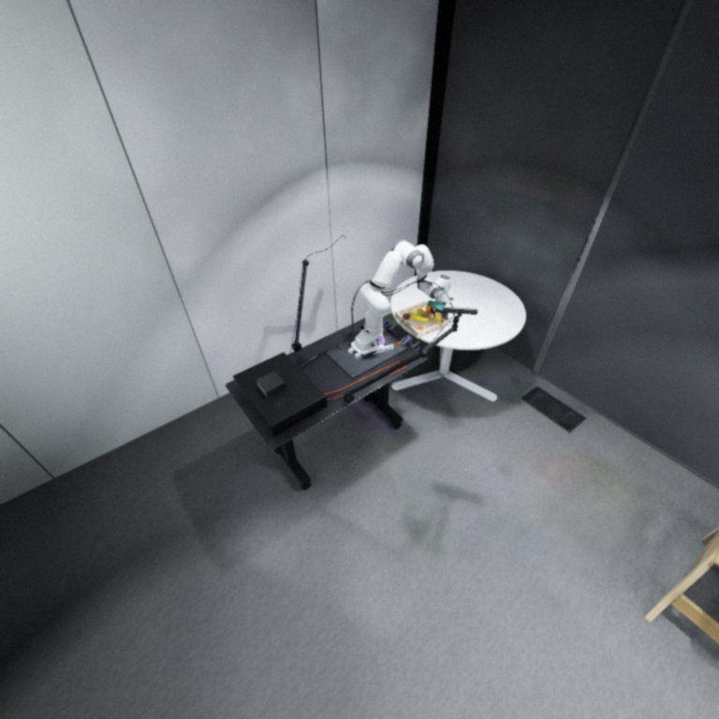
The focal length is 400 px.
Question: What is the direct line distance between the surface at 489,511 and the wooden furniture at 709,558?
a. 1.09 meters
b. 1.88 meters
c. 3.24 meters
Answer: a

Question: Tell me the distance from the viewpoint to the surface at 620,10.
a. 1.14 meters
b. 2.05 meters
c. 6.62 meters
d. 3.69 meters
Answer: b

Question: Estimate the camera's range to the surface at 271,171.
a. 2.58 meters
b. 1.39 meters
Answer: a

